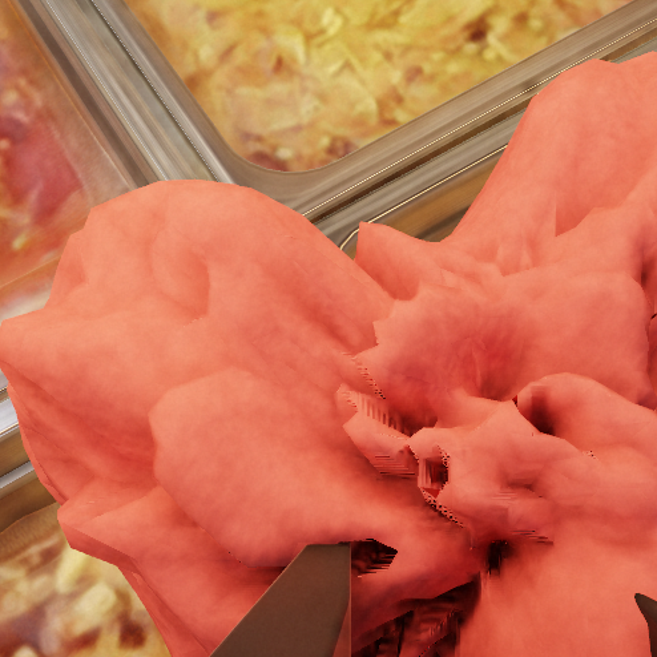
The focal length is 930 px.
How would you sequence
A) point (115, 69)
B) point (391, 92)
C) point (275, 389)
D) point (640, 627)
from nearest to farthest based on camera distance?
point (640, 627) < point (275, 389) < point (115, 69) < point (391, 92)

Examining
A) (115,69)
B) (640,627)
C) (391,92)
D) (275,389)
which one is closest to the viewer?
(640,627)

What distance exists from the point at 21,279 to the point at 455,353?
0.307m

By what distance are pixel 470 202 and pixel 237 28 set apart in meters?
0.168

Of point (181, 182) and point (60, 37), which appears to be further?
point (60, 37)

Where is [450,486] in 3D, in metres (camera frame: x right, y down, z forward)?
(0.013, 0.016, 0.098)

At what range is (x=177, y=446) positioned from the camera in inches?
3.92

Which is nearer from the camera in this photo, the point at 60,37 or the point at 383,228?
the point at 383,228

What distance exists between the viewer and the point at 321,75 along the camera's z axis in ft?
1.518

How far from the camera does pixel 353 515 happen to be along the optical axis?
9.9 cm

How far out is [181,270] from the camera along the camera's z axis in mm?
111

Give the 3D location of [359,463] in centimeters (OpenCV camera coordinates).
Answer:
(0.4, 1.5, 10.7)

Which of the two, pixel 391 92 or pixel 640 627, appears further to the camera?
pixel 391 92

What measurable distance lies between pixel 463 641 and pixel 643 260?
4.9 cm

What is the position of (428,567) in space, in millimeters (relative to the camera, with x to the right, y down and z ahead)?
(11, 25, 99)

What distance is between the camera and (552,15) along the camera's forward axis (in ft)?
1.592

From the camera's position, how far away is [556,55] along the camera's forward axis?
0.398 m

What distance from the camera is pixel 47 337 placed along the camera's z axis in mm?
106

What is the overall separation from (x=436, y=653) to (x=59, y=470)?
51mm

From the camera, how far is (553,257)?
0.115 m

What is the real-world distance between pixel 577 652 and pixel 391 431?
29mm

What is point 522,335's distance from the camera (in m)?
0.112
